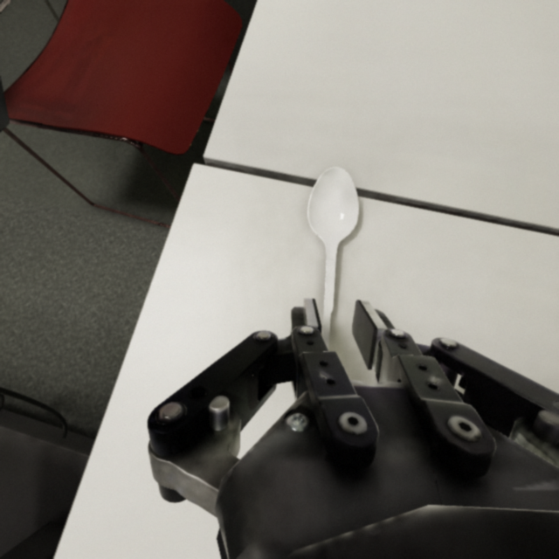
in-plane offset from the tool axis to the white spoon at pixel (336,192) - Right by 10 millimetres, up by 66 millimetres.
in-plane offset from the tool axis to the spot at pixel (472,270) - Right by 109 millimetres, up by 12 millimetres.
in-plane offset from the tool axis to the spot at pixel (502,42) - Right by 172 millimetres, up by 196 millimetres.
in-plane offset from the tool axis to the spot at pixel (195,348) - Left by 89 millimetres, down by 34 millimetres.
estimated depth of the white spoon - 216 millimetres.
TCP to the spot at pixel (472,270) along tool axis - 50 millimetres.
